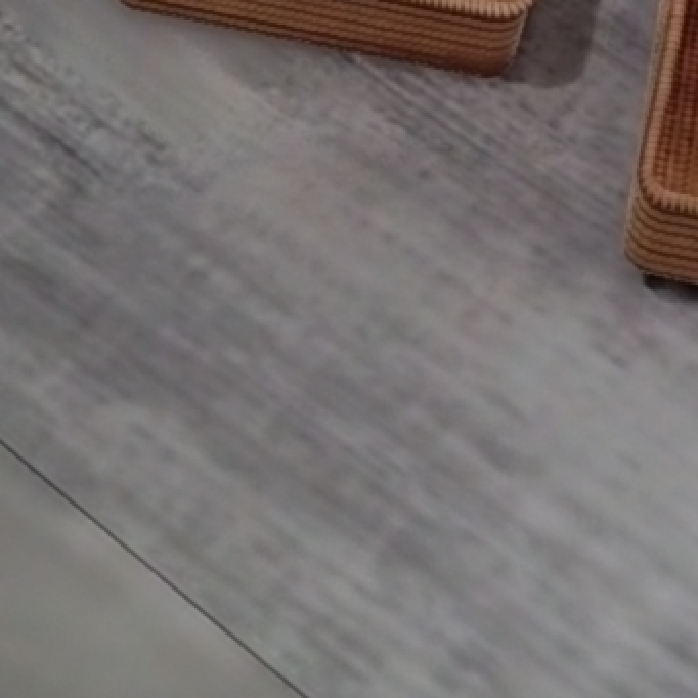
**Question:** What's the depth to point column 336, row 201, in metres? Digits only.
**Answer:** 2.95

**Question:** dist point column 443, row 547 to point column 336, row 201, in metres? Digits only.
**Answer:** 0.35

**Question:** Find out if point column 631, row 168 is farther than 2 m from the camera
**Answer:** yes

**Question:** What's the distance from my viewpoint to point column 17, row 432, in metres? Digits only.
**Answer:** 2.82

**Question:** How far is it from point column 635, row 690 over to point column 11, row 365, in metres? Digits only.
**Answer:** 0.60

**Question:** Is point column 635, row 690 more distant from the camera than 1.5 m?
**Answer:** yes

